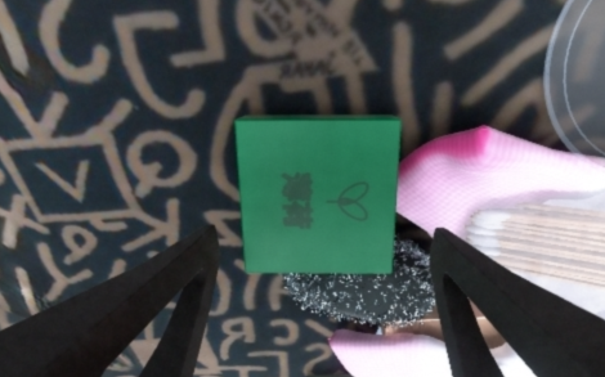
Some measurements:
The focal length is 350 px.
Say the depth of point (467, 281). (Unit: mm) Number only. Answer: 86
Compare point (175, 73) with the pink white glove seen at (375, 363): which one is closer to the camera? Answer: point (175, 73)
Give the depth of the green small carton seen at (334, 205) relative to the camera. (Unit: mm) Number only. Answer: 131
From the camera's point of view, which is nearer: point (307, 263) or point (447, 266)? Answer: point (447, 266)
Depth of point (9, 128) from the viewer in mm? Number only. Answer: 152
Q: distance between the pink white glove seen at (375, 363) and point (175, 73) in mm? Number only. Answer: 167
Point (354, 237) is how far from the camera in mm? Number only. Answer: 134
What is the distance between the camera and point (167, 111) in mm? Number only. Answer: 144
